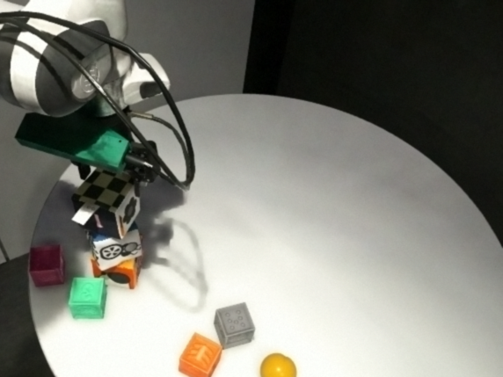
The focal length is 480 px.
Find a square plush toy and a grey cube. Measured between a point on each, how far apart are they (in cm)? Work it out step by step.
Square plush toy: pixel (114, 253), depth ≈ 81.1 cm
Grey cube: pixel (232, 332), depth ≈ 81.3 cm
Offset in the image plane ≈ 24.1 cm
Depth offset = 81.3 − 81.1 = 0.2 cm
Straight-line distance = √(offset in the image plane² + depth offset²) = √(24.1² + 0.2²) = 24.1 cm
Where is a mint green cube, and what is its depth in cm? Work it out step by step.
Location: (86, 302)
Edge pixels: (87, 277), (87, 319)
Apparent size = 319 − 277 = 42 px
Real size ≈ 7.5 cm
Distance from the camera = focal length × real size / apparent size = 480 × 7.5 / 42 = 85.7 cm
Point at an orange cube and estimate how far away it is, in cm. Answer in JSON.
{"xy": [205, 351], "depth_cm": 78.5}
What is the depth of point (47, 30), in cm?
43.4
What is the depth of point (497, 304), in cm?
95.6
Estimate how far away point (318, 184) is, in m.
1.127
